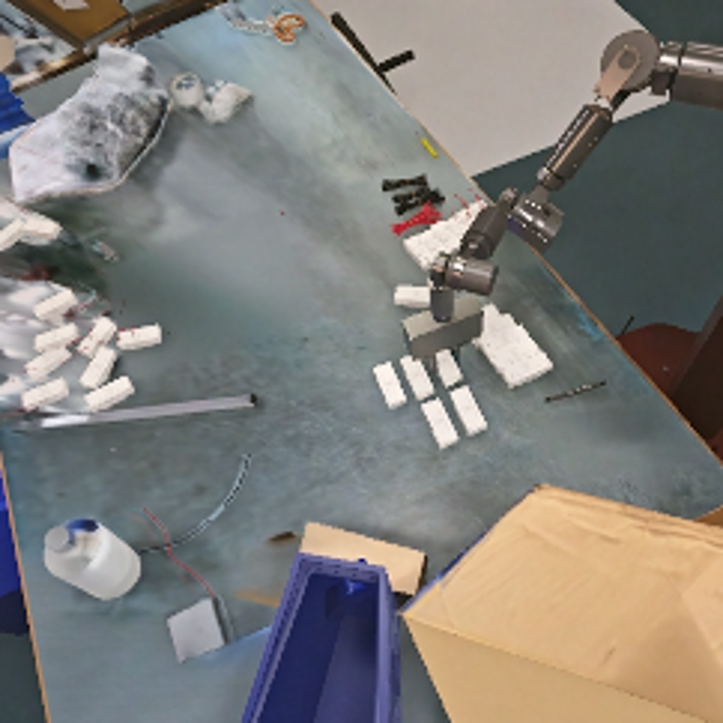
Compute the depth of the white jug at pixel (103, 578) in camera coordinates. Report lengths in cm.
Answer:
107.5
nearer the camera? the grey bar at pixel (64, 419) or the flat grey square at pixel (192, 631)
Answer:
flat grey square
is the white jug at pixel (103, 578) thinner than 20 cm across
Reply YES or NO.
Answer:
YES
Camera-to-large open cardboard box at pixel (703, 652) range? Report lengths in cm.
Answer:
72.0
